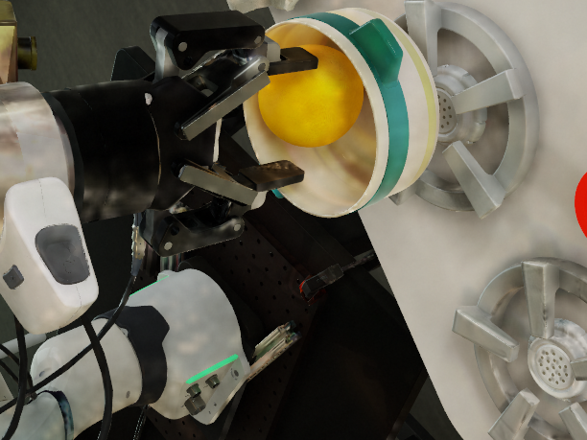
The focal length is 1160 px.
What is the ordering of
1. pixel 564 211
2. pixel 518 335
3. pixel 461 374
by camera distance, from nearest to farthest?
pixel 564 211 → pixel 518 335 → pixel 461 374

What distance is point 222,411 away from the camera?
5.027ft

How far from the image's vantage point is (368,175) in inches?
29.69

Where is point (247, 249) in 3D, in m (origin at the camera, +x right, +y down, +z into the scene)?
(-0.056, 0.037, 1.438)

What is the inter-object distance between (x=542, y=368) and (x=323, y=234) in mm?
671

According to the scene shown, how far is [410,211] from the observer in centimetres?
77.7

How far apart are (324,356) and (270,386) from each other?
0.372 feet

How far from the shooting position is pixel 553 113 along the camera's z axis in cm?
66.5

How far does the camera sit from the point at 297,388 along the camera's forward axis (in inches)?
57.68

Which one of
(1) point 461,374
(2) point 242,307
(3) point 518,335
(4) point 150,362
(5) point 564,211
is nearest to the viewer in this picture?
(5) point 564,211

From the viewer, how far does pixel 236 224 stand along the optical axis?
70.4 centimetres

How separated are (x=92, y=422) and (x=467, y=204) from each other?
2.483 feet

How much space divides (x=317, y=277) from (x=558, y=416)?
0.60 meters

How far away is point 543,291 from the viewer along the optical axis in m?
0.68

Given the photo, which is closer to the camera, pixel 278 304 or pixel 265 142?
pixel 265 142

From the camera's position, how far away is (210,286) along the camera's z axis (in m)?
1.45

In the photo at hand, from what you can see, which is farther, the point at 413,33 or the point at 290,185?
the point at 290,185

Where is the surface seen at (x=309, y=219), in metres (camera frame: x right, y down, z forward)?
(0.019, -0.001, 1.381)

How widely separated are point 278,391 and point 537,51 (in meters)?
0.89

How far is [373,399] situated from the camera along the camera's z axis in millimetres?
1361

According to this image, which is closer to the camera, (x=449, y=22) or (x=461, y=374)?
(x=449, y=22)

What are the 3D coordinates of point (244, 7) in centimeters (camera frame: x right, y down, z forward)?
(-3.6, -15.3, 83.1)

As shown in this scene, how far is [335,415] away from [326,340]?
0.323 ft
